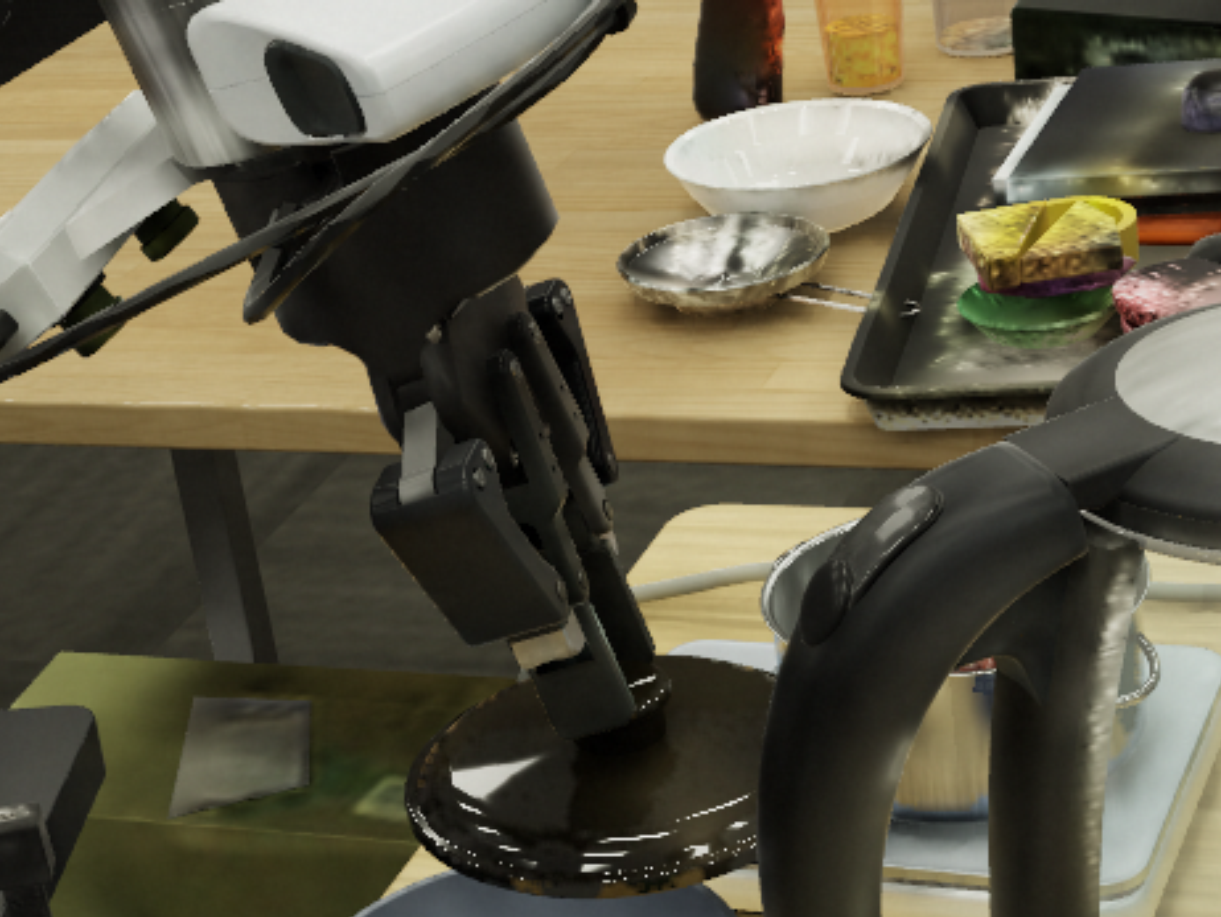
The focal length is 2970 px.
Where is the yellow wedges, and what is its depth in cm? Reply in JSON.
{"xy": [1005, 260], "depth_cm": 147.9}
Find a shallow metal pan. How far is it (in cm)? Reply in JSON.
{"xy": [709, 265], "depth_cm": 167.0}
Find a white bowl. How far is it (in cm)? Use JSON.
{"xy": [881, 144], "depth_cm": 176.9}
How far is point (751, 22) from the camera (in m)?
1.87
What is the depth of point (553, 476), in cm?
75.7
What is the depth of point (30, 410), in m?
1.66
